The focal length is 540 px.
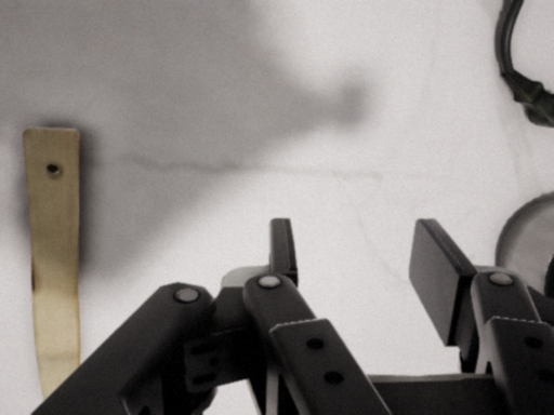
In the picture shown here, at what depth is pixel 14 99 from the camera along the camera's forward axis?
249 millimetres

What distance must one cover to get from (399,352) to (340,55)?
201mm

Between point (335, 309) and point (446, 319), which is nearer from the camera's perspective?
point (446, 319)

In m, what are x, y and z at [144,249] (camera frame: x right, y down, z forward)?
(-0.071, 0.022, 0.288)

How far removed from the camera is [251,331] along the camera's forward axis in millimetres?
118

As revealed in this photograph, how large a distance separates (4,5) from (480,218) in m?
0.297

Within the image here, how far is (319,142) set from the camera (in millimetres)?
304

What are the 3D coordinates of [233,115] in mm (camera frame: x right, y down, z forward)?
(-23, -49, 284)

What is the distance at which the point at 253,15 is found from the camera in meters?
0.273

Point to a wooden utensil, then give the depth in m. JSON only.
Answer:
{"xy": [60, 238], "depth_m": 0.264}

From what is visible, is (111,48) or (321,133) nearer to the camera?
(111,48)

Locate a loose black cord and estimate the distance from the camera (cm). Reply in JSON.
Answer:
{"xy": [535, 103], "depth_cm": 32.5}

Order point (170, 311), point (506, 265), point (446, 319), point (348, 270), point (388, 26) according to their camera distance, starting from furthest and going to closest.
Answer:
point (506, 265) → point (348, 270) → point (388, 26) → point (446, 319) → point (170, 311)

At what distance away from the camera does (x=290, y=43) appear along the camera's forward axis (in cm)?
28.3

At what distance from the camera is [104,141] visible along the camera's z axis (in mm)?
266

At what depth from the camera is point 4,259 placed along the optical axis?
10.50 inches

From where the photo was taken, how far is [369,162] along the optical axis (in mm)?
318

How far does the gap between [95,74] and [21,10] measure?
0.040m

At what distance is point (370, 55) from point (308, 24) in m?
0.041
